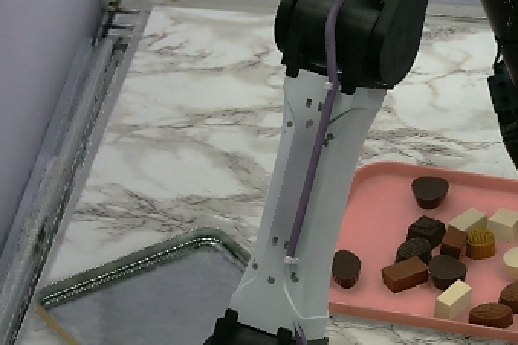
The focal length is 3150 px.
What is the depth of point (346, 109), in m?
2.291
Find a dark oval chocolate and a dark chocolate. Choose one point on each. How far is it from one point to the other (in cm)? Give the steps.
Dark oval chocolate: at (457, 270), depth ≈ 265.6 cm
Dark chocolate: at (343, 267), depth ≈ 266.0 cm
Gap across the image ≈ 9.7 cm
Depth gap = 266.0 - 265.6 = 0.4 cm
Distance = sqrt(gap across the image^2 + depth gap^2) = sqrt(9.7^2 + 0.4^2) = 9.7 cm
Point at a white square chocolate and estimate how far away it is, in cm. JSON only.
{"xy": [515, 226], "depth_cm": 271.7}
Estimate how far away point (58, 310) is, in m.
2.636
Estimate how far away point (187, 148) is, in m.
2.840
